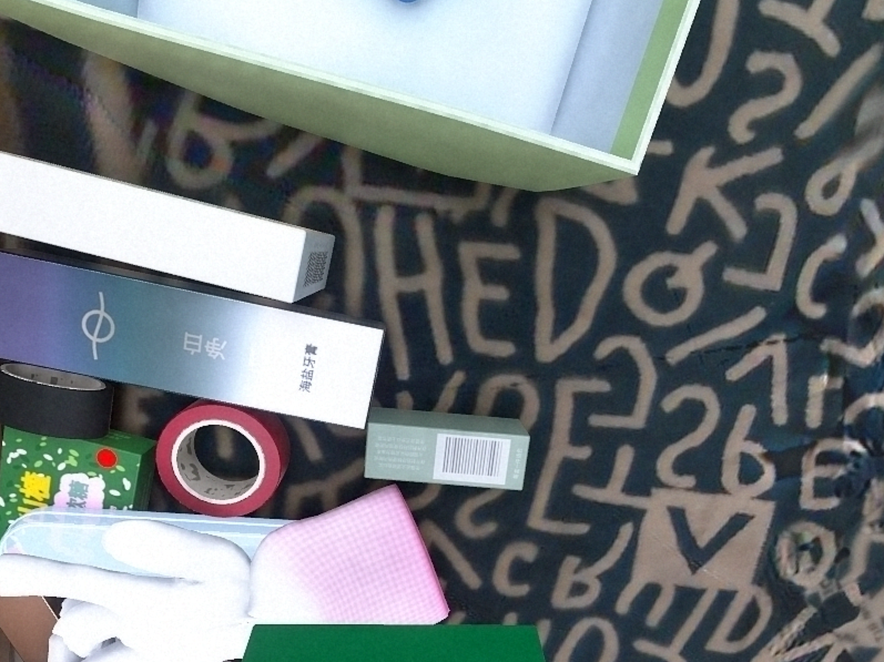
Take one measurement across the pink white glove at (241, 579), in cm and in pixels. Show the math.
True size ≈ 13.0 cm
Edges: (67, 646), (411, 515)
Apparent size = sqrt((411 - 67)^2 + (646 - 515)^2) = 368 px
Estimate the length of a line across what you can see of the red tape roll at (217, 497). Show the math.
True size ≈ 4.8 cm
Edges: (156, 447), (284, 472)
Apparent size = sqrt((284 - 156)^2 + (472 - 447)^2) = 130 px
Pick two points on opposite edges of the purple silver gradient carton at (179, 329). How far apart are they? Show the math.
True size ≈ 4.0 cm
Edges: (167, 392), (188, 283)
Apparent size = sqrt((188 - 167)^2 + (392 - 283)^2) = 111 px
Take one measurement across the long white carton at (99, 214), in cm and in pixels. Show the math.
True size ≈ 2.0 cm
Edges: (90, 253), (108, 178)
Apparent size = sqrt((108 - 90)^2 + (253 - 178)^2) = 77 px
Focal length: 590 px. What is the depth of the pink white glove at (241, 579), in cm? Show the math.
Distance = focal length * true size / apparent size = 590 * 13.0 / 368 = 20.8 cm
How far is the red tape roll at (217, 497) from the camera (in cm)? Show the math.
Distance = focal length * true size / apparent size = 590 * 4.8 / 130 = 21.8 cm
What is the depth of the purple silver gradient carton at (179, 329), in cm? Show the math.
Distance = focal length * true size / apparent size = 590 * 4.0 / 111 = 21.3 cm
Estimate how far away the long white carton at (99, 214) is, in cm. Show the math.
Distance = focal length * true size / apparent size = 590 * 2.0 / 77 = 15.3 cm
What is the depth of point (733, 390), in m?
0.233
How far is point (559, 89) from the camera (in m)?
0.202
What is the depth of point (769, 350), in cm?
22.9
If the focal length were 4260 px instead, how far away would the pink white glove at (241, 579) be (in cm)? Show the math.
Distance = focal length * true size / apparent size = 4260 * 13.0 / 368 = 150.5 cm
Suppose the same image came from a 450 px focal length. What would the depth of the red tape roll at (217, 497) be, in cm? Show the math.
Distance = focal length * true size / apparent size = 450 * 4.8 / 130 = 16.6 cm
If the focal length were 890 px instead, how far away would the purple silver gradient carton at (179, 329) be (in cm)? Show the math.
Distance = focal length * true size / apparent size = 890 * 4.0 / 111 = 32.1 cm
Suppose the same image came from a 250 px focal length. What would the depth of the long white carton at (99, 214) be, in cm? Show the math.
Distance = focal length * true size / apparent size = 250 * 2.0 / 77 = 6.5 cm
